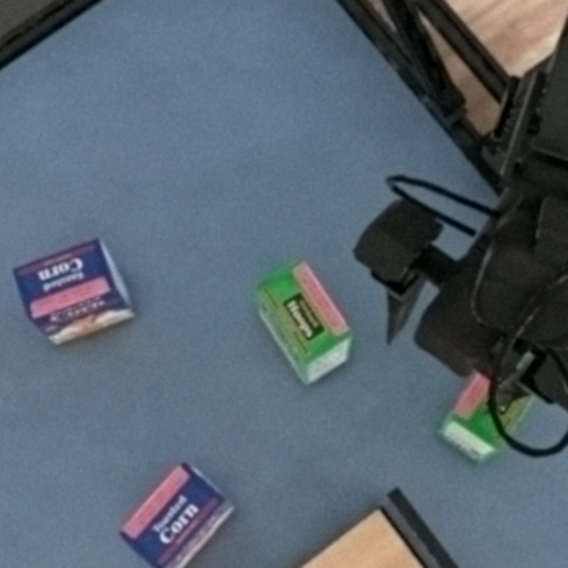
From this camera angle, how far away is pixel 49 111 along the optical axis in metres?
1.198

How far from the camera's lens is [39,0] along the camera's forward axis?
203.7 centimetres

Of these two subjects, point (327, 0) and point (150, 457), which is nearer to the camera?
point (150, 457)

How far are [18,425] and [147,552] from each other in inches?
8.07

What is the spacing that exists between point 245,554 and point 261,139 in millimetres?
364

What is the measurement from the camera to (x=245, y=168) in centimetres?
118.3

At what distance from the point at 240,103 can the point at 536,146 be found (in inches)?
18.16

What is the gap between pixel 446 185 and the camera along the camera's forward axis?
117.6 centimetres

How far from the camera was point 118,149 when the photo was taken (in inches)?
46.82

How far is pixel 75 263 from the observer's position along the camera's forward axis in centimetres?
104.4

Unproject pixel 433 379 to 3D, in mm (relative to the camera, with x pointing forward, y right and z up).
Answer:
(1139, 128, -81)

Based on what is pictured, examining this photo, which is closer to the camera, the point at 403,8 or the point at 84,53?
the point at 403,8

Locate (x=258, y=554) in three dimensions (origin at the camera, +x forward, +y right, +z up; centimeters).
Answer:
(111.1, -2.1, -22.4)

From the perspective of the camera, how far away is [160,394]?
114.1 cm

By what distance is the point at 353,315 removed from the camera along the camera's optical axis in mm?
1152

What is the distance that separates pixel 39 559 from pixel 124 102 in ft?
1.346
